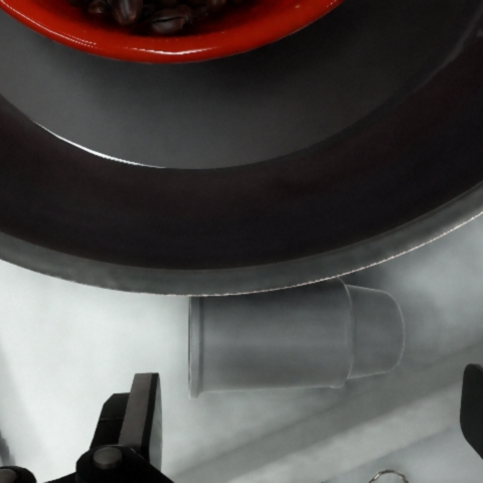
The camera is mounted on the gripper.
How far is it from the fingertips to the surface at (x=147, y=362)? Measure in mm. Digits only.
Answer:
77
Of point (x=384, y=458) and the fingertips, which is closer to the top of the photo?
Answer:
the fingertips
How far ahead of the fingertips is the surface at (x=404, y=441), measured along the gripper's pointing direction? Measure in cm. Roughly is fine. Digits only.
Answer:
2
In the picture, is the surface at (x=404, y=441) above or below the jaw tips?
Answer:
below
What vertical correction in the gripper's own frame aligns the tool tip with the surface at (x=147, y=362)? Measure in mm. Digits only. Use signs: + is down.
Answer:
19
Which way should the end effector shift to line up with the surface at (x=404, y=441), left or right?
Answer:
right
